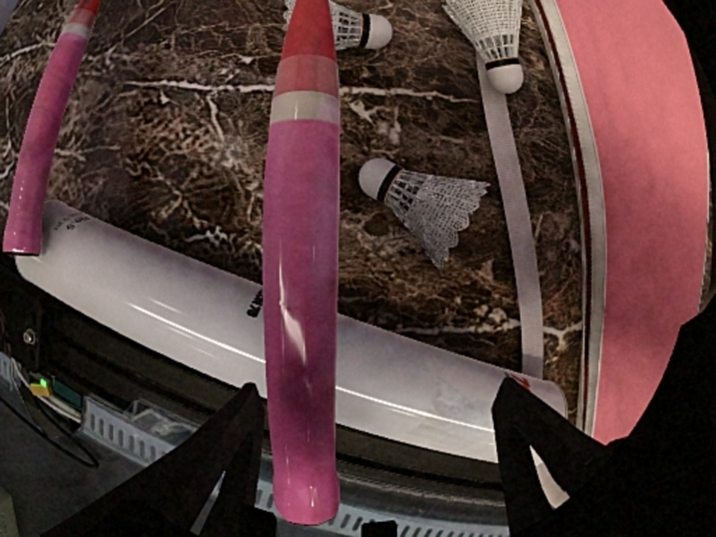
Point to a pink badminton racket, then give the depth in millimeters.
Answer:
(294, 374), 117 millimeters

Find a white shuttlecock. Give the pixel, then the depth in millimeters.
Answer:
(389,178), 217 millimeters

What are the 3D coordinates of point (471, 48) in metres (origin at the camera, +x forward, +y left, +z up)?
(0.238, -0.088, 0.171)

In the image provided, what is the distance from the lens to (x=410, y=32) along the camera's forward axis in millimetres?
236

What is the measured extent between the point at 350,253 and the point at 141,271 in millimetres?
135

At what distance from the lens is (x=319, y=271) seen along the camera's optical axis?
0.114 m

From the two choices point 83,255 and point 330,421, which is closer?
point 330,421

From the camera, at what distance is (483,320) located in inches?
9.99

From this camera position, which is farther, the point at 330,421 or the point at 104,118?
the point at 104,118

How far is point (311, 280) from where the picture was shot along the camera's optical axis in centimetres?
11.3

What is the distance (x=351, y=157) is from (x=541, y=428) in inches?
8.24

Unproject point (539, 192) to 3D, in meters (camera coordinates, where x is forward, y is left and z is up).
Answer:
(0.248, -0.136, 0.057)

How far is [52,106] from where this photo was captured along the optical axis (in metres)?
0.161

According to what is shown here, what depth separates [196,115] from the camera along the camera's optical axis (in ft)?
0.777

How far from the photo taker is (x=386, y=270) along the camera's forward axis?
249 mm

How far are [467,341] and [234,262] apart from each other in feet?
0.580

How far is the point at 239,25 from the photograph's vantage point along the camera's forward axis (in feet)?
0.761

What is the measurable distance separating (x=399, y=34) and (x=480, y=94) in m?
0.077

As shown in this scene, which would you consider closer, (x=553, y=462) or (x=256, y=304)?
(x=553, y=462)
